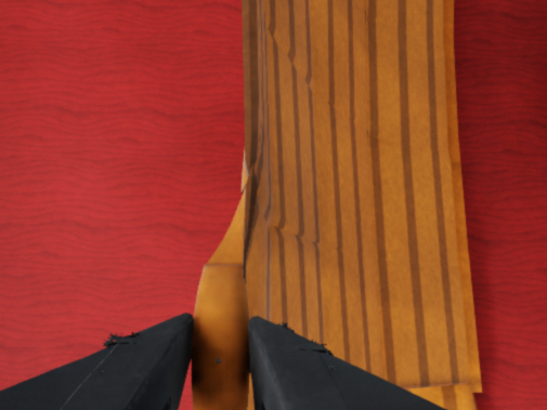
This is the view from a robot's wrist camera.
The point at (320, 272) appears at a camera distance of 31.3 centimetres.
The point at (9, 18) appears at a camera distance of 49.0 centimetres.
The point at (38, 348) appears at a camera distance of 43.2 centimetres.
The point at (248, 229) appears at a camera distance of 17.8 centimetres.
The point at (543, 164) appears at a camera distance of 47.6 centimetres.
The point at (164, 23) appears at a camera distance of 49.3 centimetres.
